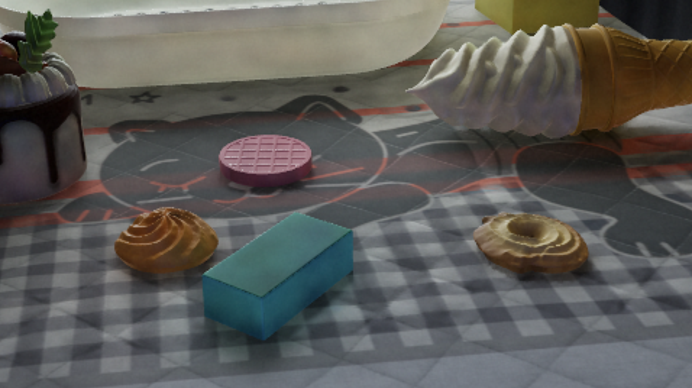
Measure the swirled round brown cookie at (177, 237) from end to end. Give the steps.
Actual span ≈ 4.0 cm
Edge pixels: (117, 256), (210, 227)
Span in pixels = √((210 - 117)² + (256 - 227)²) = 97 px
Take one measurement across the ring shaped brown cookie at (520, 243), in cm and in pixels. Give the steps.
Actual span ≈ 4.2 cm
Edge pixels: (476, 243), (585, 243)
Span in pixels = 585 - 476 = 109 px
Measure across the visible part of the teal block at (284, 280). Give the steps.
Actual span ≈ 3.3 cm
Edge pixels: (252, 240), (305, 306)
Span in pixels = √((305 - 252)² + (306 - 240)²) = 85 px
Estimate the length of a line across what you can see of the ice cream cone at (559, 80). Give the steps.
Actual span ≈ 5.4 cm
Edge pixels: (558, 26), (561, 137)
Span in pixels = √((561 - 558)² + (137 - 26)²) = 111 px
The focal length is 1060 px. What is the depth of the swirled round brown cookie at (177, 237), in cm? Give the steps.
Depth = focal length · actual span / span in pixels = 1060 · 4.0 / 97 = 43.7 cm
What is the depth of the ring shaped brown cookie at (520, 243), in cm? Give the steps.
Depth = focal length · actual span / span in pixels = 1060 · 4.2 / 109 = 40.8 cm
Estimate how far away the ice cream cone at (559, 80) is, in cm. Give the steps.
Depth = focal length · actual span / span in pixels = 1060 · 5.4 / 111 = 51.6 cm
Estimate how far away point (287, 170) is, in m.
0.489
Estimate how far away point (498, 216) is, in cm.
43.7
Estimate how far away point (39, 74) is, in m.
0.484
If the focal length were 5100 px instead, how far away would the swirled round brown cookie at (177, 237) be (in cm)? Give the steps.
Depth = focal length · actual span / span in pixels = 5100 · 4.0 / 97 = 210.3 cm
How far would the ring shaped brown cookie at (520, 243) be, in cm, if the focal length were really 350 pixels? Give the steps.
Depth = focal length · actual span / span in pixels = 350 · 4.2 / 109 = 13.5 cm
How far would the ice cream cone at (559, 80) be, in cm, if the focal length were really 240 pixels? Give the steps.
Depth = focal length · actual span / span in pixels = 240 · 5.4 / 111 = 11.7 cm
